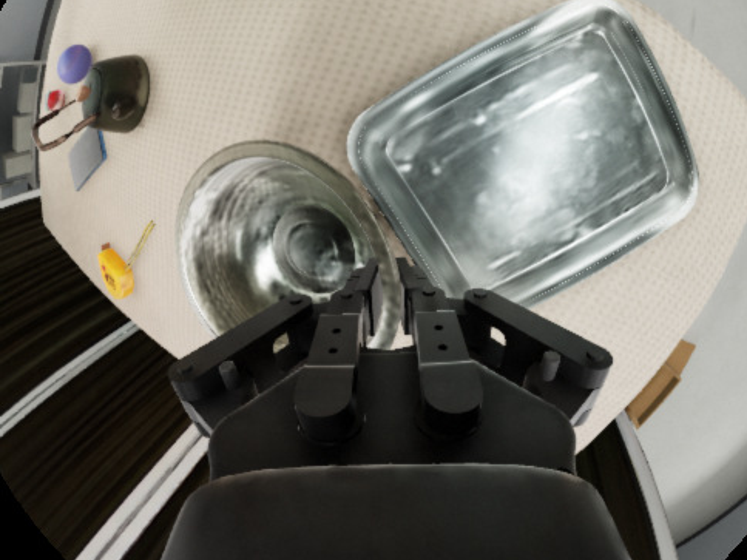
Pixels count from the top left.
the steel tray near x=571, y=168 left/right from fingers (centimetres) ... right 14
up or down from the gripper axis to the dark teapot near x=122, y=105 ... up
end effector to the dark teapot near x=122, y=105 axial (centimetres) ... 13
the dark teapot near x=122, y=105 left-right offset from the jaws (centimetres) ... left 29
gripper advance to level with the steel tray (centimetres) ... 8
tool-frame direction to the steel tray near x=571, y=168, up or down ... up
